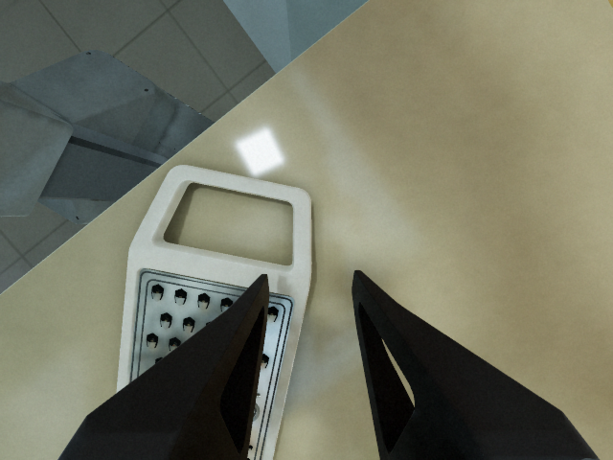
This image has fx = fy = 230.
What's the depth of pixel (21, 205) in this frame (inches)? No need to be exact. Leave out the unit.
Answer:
14
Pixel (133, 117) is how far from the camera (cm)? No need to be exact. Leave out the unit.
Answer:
65
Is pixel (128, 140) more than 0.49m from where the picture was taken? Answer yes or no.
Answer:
Yes.
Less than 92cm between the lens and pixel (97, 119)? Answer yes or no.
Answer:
Yes.
